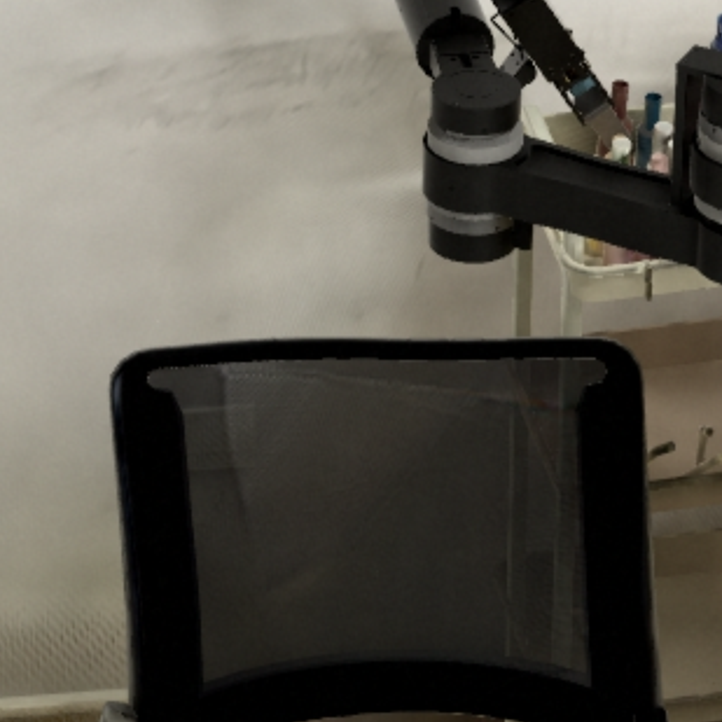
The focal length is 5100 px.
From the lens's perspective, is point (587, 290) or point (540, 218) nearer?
point (540, 218)

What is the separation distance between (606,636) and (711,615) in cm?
54.4

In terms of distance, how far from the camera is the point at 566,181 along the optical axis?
4.117 meters

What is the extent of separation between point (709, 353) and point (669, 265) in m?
0.391

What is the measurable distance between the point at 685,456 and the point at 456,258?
2.176ft

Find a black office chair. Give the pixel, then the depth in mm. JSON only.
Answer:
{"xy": [477, 585], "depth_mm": 4505}

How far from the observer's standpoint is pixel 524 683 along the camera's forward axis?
451.5 cm

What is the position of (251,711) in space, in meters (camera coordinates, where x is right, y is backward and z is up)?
(-0.097, -4.511, -0.310)

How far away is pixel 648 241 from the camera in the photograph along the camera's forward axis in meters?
4.102

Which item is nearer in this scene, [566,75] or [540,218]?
[540,218]

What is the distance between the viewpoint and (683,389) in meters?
4.876

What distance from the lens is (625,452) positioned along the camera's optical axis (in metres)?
4.445

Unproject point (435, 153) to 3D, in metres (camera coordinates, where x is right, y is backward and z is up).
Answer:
(0.061, -4.153, 0.169)

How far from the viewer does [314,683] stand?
4517 millimetres

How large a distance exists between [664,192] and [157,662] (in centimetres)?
68.4

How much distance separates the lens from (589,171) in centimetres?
414.1

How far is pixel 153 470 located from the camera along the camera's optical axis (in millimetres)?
4451
